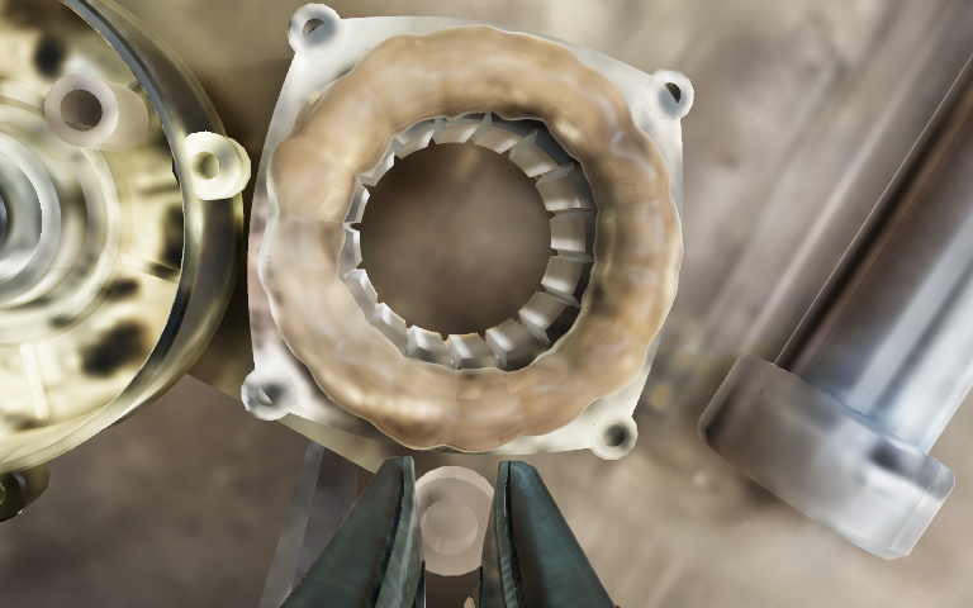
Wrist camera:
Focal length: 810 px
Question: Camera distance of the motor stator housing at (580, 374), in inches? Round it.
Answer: about 6 in

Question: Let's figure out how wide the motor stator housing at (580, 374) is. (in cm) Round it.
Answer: about 8 cm

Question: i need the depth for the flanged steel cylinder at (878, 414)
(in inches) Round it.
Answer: about 6 in

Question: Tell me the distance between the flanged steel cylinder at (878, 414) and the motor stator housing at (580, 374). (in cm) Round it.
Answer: about 7 cm

